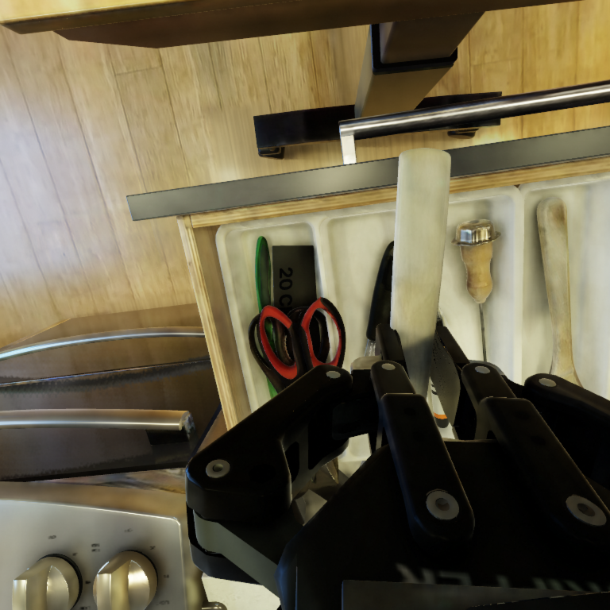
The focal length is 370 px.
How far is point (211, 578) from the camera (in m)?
0.332
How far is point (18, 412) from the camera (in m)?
0.463
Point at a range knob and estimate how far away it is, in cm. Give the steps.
Position in the image: (132, 573)
Edges: (94, 579), (157, 579)
Span in the image = 157 - 94 = 63 px
True span ≈ 5.0 cm
Distance from the camera = focal length * true span / span in the image = 370 * 5.0 / 63 = 29.4 cm
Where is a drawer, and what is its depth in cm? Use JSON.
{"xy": [199, 230], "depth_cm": 33.1}
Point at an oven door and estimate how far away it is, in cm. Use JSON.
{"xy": [51, 356], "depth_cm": 84.4}
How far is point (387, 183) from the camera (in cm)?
27.5
